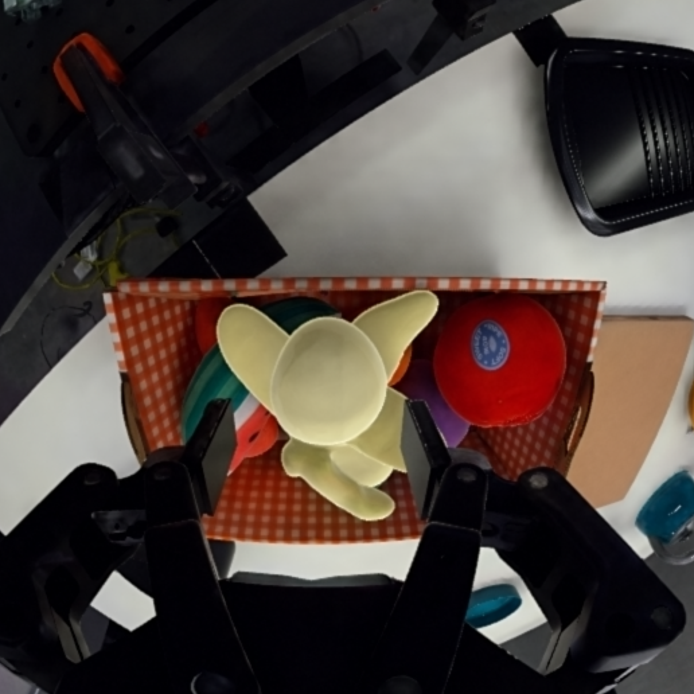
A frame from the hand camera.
Please report the distance between the lens and the spot at (422, 369). Measure in centimeters. Number only. 24.0
How far is the teal kettle at (686, 492) from me, looking through this camera, in centimeters? Number only. 37.6
which of the round red toy fruit at (514, 373) and the black rectangular pan at (635, 160) does the camera see from farther away black rectangular pan
